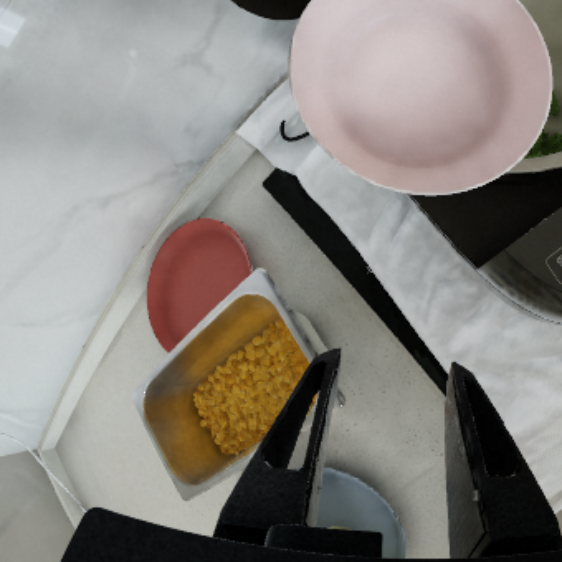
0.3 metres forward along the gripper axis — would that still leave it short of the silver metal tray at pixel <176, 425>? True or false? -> false
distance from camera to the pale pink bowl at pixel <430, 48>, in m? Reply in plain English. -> Along the camera's viewing axis, the pale pink bowl at pixel <430, 48> is 0.158 metres out.
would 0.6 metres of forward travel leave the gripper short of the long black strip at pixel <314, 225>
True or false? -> false
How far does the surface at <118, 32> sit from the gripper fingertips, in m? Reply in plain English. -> The surface at <118, 32> is located 0.388 metres from the end effector's fingertips.
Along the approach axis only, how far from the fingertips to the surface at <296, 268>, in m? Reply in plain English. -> The forward offset of the surface at <296, 268> from the gripper's fingertips along the tool axis is 0.322 metres.
